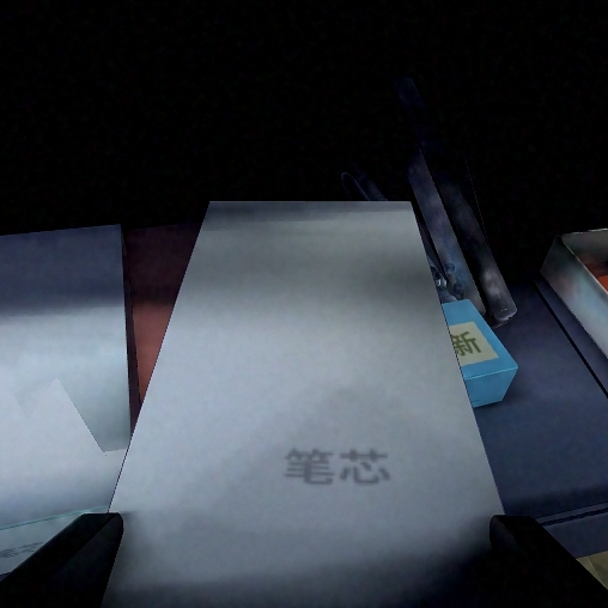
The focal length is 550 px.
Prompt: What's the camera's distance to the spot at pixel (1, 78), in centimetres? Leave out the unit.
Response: 38.9

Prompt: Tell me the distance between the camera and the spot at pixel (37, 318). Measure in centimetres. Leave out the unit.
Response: 22.3

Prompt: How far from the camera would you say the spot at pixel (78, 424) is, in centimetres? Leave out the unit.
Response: 18.9

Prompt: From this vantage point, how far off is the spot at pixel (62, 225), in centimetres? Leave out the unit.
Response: 31.6

